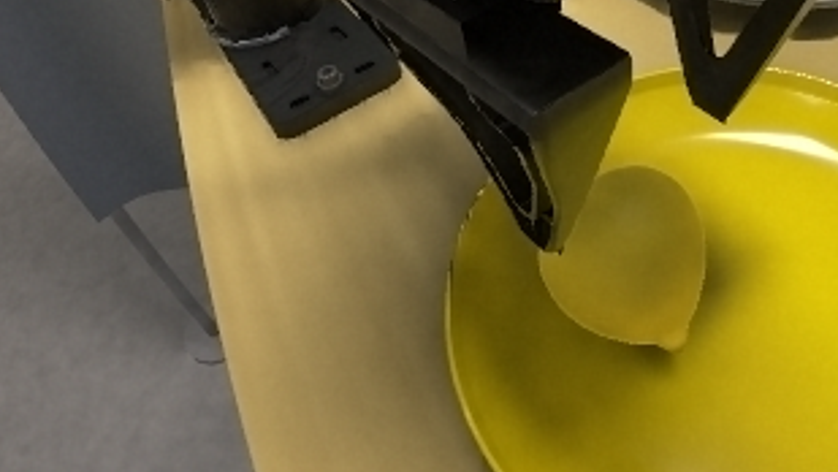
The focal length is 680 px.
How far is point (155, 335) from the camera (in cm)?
113.5
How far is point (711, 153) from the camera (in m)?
0.249
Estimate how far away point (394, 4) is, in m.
0.115
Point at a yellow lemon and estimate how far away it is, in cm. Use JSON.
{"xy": [633, 210], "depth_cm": 17.9}
